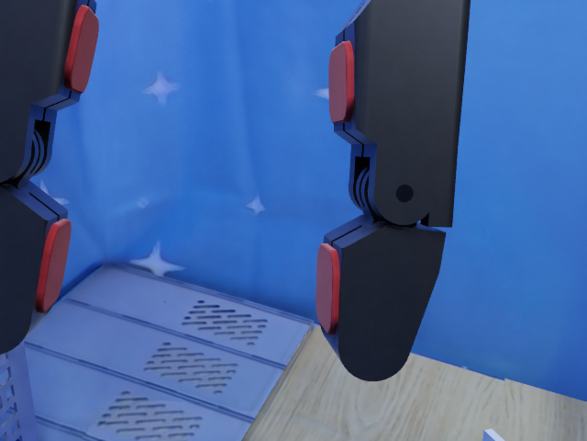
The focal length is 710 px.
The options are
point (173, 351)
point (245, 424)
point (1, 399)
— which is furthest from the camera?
point (173, 351)

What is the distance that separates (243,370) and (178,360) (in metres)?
0.068

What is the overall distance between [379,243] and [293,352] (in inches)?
20.87

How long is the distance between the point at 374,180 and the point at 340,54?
4.5 centimetres

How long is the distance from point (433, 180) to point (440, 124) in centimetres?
1.9

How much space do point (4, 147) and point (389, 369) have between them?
144 millimetres

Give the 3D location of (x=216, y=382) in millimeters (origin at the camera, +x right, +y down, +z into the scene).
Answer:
(-76, 160, 704)

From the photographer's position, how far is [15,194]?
225mm

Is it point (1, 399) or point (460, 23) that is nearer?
point (460, 23)

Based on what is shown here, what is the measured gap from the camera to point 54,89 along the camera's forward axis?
219 millimetres

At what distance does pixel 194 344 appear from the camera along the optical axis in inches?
29.50

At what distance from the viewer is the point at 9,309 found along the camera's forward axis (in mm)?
225

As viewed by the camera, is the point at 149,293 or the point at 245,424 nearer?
the point at 245,424

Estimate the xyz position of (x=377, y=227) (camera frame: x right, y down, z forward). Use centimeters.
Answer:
(2.8, 0.2, 24.2)

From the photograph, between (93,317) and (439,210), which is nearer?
(439,210)

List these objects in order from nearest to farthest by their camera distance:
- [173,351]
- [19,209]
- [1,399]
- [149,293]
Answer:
1. [19,209]
2. [1,399]
3. [173,351]
4. [149,293]

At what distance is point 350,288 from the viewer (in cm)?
23.9

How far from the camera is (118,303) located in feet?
2.623

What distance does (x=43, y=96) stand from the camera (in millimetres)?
219

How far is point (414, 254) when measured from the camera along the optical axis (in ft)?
0.790

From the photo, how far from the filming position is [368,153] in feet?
0.806

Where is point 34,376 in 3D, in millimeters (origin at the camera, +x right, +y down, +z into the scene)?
(-251, 151, 692)

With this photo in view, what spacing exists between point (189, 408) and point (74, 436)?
0.105 meters
